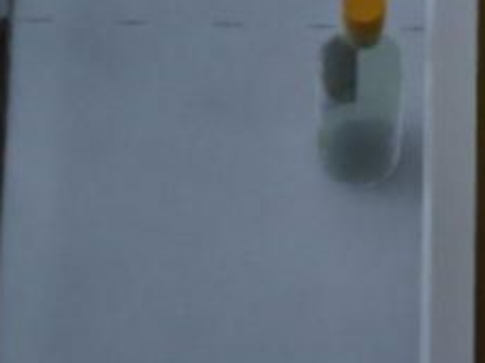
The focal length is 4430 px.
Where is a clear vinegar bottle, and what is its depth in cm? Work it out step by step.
Position in the image: (353, 75)
Edge pixels: (316, 105), (401, 105)
Size in the image = 401 − 316 = 85 px
Actual size ≈ 6.7 cm
Depth = focal length × actual size / size in the image = 4430 × 6.7 / 85 = 349.2 cm
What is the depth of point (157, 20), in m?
3.623
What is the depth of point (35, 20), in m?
3.624
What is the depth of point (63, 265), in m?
3.517
